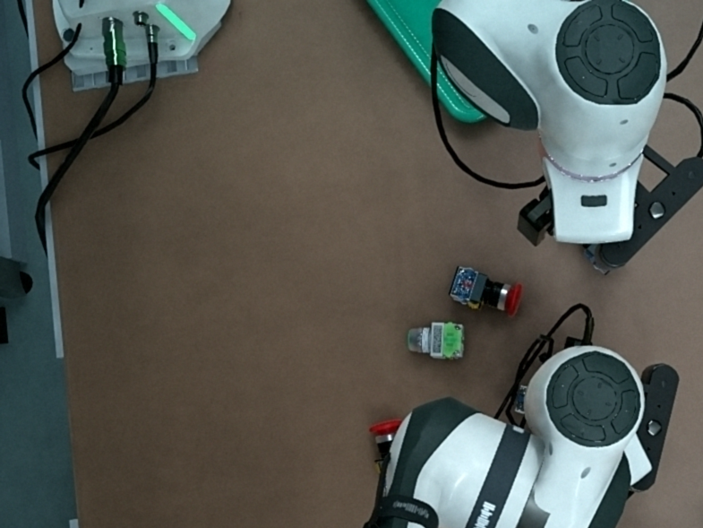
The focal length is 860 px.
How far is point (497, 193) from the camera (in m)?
1.021
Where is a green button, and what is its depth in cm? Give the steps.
Position in the image: (444, 343)
Edges: (408, 341), (463, 341)
Size in pixels = 463 - 408 = 55 px
Real size ≈ 6.3 cm
Depth = focal length × real size / size in pixels = 860 × 6.3 / 55 = 98.5 cm
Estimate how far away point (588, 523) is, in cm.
64.3
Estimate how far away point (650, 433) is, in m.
0.796
